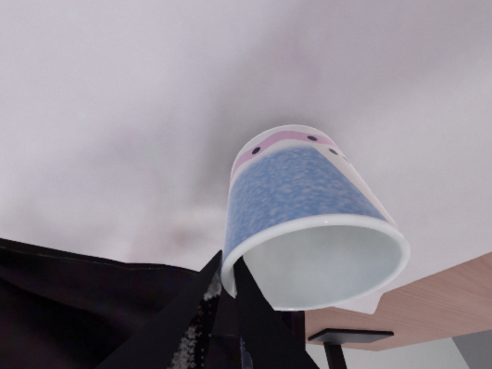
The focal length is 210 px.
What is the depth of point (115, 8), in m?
0.103
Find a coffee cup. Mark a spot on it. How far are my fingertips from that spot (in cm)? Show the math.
Where the fingertips would meet: at (229, 253), depth ≈ 11.2 cm
Coffee cup: at (272, 216), depth ≈ 7.7 cm
Forward = object depth - fingertip depth = 7.7 - 11.2 = -3.5 cm
Right of the fingertips ≈ 1.9 cm
Down from the fingertips ≈ -1.9 cm
Distance = sqrt(forward^2 + right^2 + down^2) = sqrt((-3.5)^2 + 1.9^2 + (-1.9)^2) = 4.4 cm
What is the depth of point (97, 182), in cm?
17.2
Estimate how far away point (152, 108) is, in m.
0.138
